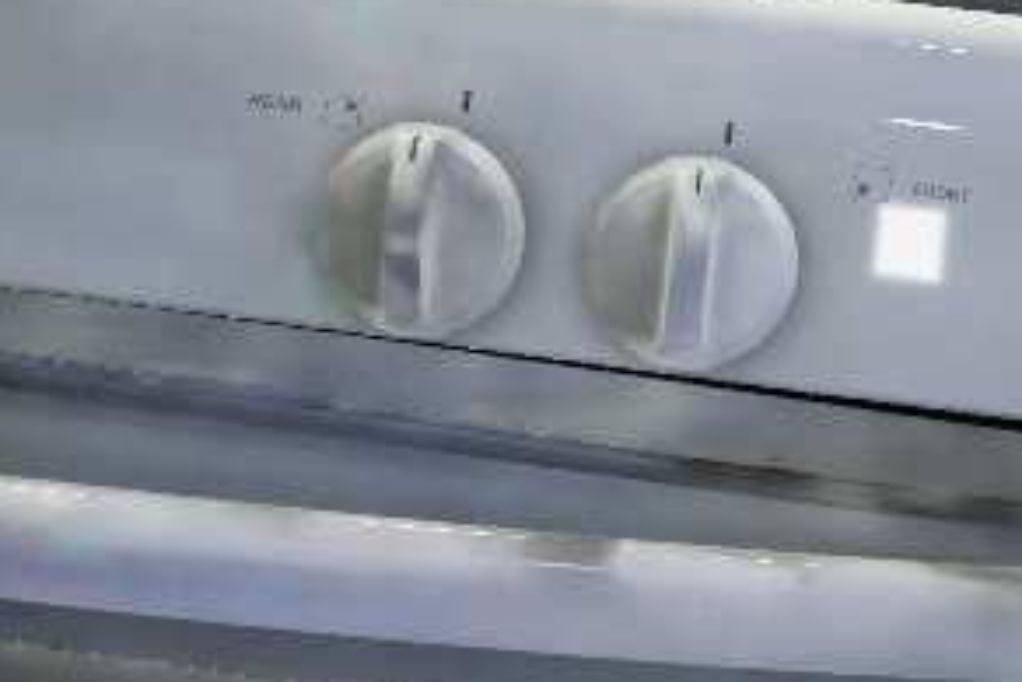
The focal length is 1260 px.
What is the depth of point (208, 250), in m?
0.356
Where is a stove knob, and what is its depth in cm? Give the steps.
Position in the image: (414, 194)
Opposite edges: (373, 136), (467, 324)
Size in pixels = √((467 − 373)² + (324 − 136)²) = 210 px
Physical size ≈ 5.7 cm
Distance from the camera = focal length × physical size / size in pixels = 1260 × 5.7 / 210 = 34.2 cm
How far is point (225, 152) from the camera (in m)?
0.355
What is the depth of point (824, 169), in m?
0.348
